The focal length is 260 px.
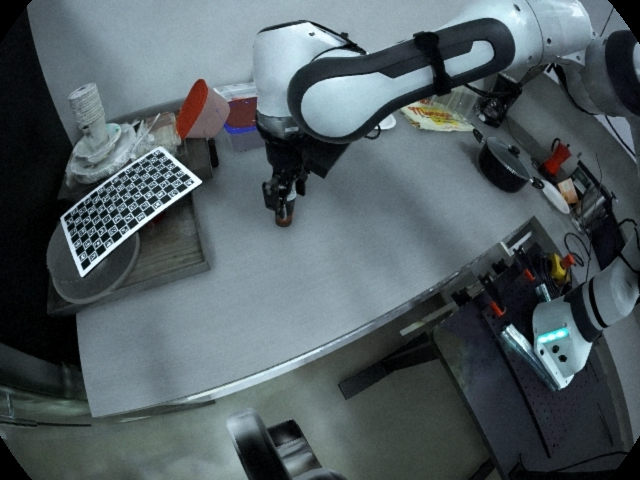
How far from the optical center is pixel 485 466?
0.868 meters

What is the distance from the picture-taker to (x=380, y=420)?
43.58 inches

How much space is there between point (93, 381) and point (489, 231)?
1.073m

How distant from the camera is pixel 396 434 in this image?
1.066 m

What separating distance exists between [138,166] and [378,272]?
1.943 feet

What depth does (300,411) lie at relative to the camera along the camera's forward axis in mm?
1090

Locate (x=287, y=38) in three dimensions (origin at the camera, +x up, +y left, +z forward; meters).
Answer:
(0.243, 0.039, 0.244)

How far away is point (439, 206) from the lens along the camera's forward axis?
27.55 inches

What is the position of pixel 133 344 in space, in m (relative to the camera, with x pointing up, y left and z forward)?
(-0.195, 0.348, 0.367)

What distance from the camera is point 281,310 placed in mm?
464

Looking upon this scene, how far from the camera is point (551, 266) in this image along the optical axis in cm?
54.9

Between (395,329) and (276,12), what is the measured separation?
1.592 m

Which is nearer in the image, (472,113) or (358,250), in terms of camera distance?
(358,250)

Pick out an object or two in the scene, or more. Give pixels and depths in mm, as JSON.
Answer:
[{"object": "black cooking pot", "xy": [485, 162], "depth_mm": 822}, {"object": "checkered marker board", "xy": [114, 215], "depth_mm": 391}, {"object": "tilted container", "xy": [218, 108], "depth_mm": 569}]

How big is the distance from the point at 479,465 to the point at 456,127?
1.975 m

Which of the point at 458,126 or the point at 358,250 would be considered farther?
the point at 458,126

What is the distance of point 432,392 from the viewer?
121.8cm
